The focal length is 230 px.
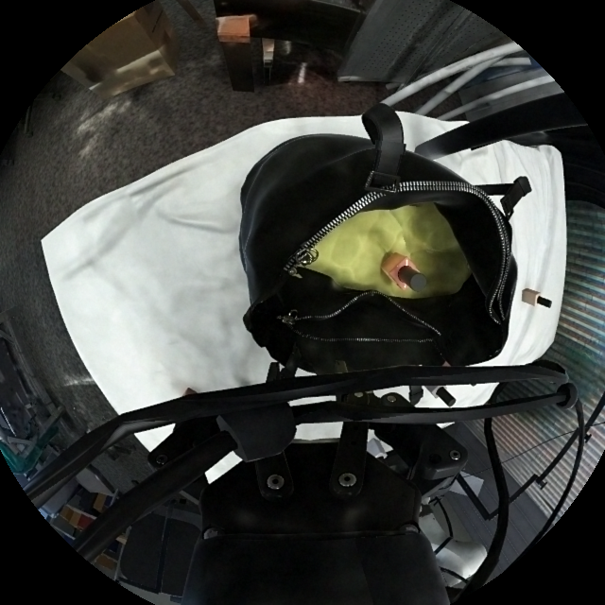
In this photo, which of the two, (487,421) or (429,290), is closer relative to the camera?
(487,421)

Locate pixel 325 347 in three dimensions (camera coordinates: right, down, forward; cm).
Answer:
(2.6, 5.0, 25.5)

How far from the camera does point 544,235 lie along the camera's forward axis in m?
0.328

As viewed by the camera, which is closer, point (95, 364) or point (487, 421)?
point (487, 421)

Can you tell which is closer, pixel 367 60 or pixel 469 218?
pixel 469 218

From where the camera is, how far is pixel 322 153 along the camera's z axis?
0.162 metres

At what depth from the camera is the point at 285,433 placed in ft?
0.158

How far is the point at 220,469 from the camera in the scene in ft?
1.200

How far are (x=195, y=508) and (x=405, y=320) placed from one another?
1718 millimetres

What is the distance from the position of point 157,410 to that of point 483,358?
0.257 meters

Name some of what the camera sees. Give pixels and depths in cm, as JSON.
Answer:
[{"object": "salmon nail polish bottle", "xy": [394, 264], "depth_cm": 22.6}, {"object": "black bag", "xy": [276, 216], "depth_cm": 14.8}]

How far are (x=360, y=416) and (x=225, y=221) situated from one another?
0.794 ft

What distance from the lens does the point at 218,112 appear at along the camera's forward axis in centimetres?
80.4

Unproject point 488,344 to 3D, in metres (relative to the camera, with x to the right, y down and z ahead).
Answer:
(0.187, 0.042, 0.178)

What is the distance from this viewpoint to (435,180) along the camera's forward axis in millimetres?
122

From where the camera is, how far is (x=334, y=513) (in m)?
0.054

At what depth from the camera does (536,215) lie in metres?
0.308

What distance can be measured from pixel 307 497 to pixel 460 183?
19.0 centimetres
